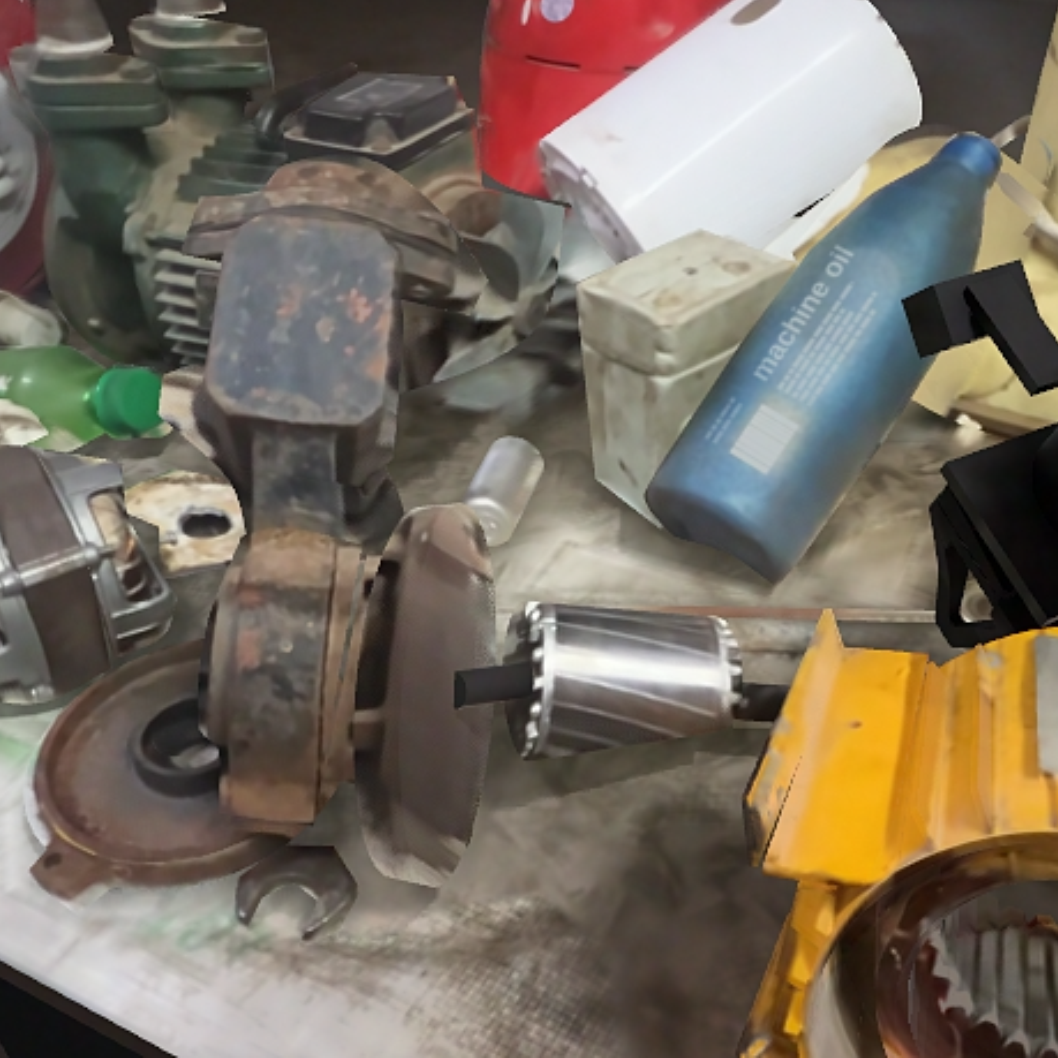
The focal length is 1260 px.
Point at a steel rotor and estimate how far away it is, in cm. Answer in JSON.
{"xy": [625, 690], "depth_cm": 45.3}
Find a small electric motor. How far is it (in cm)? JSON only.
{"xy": [40, 563], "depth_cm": 51.5}
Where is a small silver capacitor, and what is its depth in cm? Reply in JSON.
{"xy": [492, 489], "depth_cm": 61.4}
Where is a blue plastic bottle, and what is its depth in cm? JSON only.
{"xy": [923, 231], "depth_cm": 59.7}
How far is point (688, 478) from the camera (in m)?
0.563
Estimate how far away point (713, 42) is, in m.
0.667
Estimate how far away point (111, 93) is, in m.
0.647
